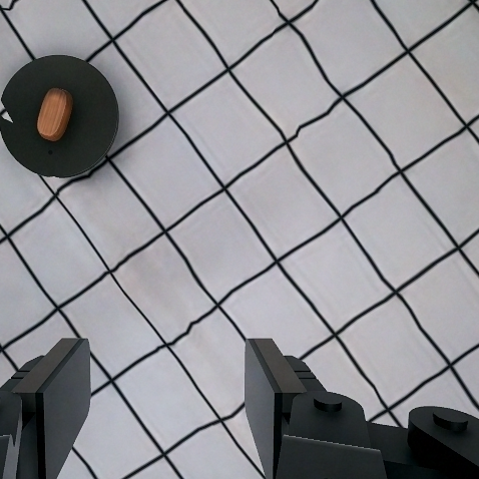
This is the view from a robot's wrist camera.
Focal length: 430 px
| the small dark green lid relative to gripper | left 5.1 centimeters, up 9.1 centimeters, forward 10.3 centimeters |
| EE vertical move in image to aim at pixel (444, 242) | up |
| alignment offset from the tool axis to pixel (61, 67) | left 5.6 centimeters, up 11.3 centimeters |
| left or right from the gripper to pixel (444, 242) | right |
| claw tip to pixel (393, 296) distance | 15.2 centimeters |
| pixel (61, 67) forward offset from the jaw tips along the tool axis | 10.5 centimeters |
